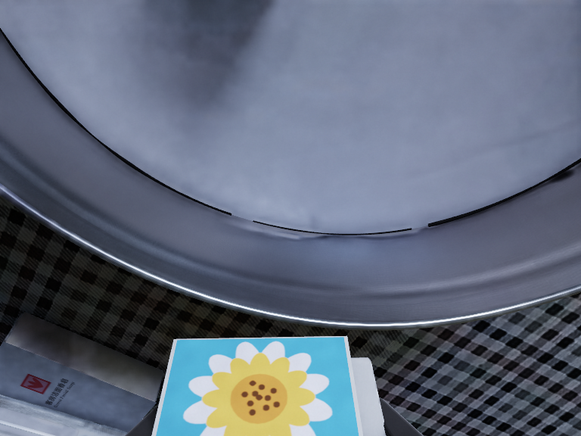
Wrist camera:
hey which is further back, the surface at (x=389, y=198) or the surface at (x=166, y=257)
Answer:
the surface at (x=389, y=198)
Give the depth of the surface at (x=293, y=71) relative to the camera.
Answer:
around 172 mm
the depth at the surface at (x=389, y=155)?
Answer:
around 190 mm
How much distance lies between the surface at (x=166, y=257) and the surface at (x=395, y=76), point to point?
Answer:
around 103 mm
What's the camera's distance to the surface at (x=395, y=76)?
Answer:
around 174 mm
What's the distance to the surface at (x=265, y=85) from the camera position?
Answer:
around 174 mm
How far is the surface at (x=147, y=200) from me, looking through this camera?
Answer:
around 176 mm
